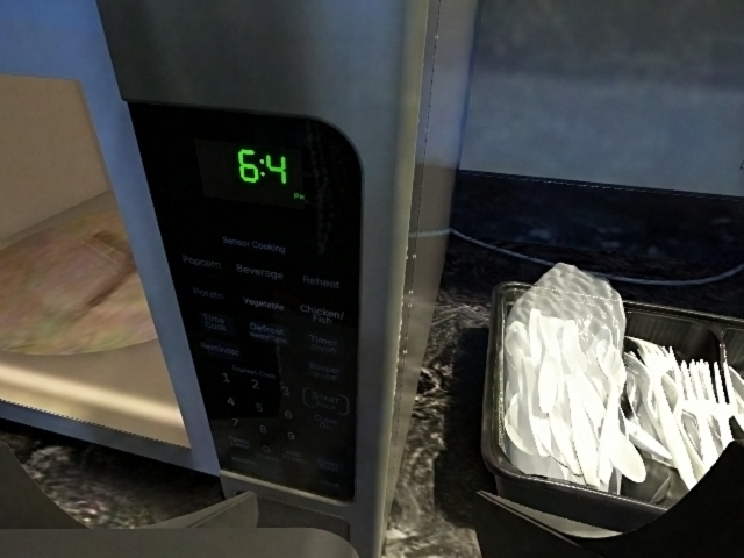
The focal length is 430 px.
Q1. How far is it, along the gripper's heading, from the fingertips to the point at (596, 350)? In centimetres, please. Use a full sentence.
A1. Depth-wise, along the approach, the point at (596, 350) lies in front of the fingers by 20.9 centimetres.

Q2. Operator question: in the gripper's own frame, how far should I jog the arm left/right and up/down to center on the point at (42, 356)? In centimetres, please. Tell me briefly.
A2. Move 28.9 centimetres left and 8.9 centimetres down.

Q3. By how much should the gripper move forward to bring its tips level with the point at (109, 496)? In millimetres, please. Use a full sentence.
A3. Projected onto the approach axis, the distance from the fingertips to the point at (109, 496) comes to 133 millimetres.

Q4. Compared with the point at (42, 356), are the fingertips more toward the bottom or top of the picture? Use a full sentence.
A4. The fingertips are closer to the bottom edge than the point at (42, 356).

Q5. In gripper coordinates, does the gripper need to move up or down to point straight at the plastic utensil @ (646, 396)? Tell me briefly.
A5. Shift down.

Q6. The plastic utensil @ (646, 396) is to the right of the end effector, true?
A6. Yes

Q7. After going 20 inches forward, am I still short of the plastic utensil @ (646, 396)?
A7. No

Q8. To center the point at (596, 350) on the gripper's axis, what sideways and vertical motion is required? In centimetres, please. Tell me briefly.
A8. The gripper should go 19.9 centimetres right and 7.7 centimetres down.

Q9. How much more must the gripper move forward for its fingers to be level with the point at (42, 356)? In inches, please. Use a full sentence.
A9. The fingertips would come level with the point at (42, 356) after a forward move of 8.9 inches.

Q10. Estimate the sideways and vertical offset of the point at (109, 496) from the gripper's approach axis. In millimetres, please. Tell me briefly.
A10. Move the gripper 195 millimetres left and 154 millimetres down.

